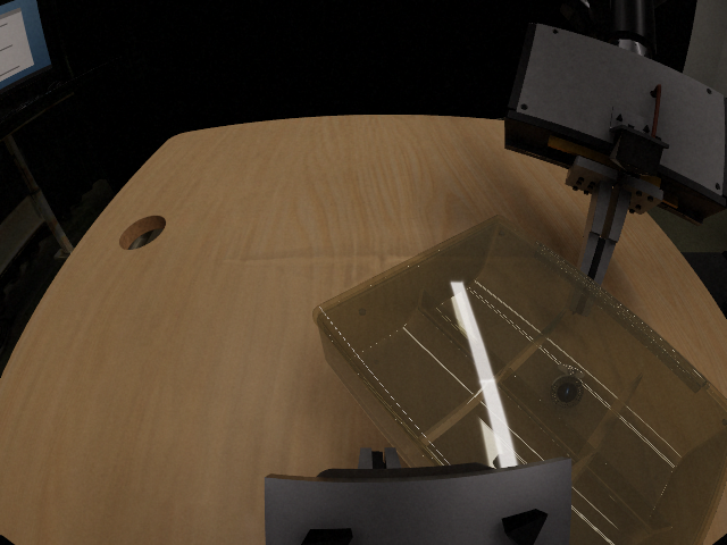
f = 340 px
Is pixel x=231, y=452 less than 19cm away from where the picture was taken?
yes

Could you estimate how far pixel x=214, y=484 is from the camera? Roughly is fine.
13cm

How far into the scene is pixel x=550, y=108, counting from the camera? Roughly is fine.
16cm

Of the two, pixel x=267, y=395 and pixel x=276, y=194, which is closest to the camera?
pixel x=267, y=395

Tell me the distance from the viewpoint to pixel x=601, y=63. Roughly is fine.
15cm

